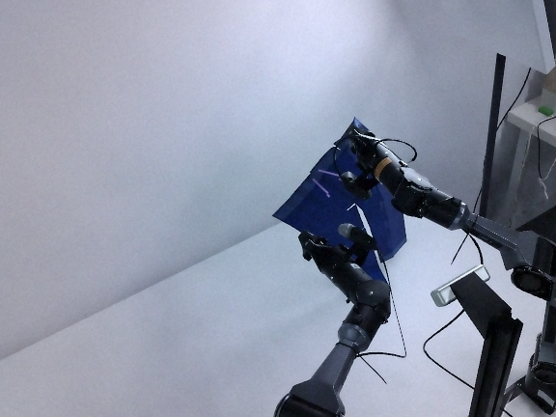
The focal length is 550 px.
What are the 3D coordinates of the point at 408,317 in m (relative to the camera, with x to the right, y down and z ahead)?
(0.339, 0.282, 1.412)

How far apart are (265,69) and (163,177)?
38.4 centimetres

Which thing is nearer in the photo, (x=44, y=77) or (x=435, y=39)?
(x=44, y=77)

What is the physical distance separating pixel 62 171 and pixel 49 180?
34 millimetres

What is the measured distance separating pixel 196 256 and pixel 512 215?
4.462 feet

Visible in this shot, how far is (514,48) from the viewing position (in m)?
1.20

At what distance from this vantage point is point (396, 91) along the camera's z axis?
1.69 m

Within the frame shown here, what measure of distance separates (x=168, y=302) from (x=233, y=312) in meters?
0.20

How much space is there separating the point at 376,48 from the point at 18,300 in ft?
3.86

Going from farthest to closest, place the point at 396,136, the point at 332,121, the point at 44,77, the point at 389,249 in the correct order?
the point at 396,136 > the point at 332,121 > the point at 389,249 > the point at 44,77

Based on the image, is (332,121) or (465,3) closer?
(465,3)

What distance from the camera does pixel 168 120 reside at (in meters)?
1.34

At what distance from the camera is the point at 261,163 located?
157.1cm

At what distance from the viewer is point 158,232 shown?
1.52 metres

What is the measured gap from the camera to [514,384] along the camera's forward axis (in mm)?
1252

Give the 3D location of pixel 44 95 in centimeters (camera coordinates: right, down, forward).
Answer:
(-49.0, -23.9, 116.5)

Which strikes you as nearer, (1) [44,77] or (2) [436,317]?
(1) [44,77]

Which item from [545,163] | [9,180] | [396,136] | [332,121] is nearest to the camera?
[9,180]

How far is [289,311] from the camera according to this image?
4.838ft

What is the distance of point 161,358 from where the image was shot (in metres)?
1.42

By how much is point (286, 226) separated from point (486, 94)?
0.88m

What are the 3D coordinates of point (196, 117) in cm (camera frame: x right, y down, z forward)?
(-20.4, -22.9, 137.9)

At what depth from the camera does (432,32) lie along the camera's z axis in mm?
1627
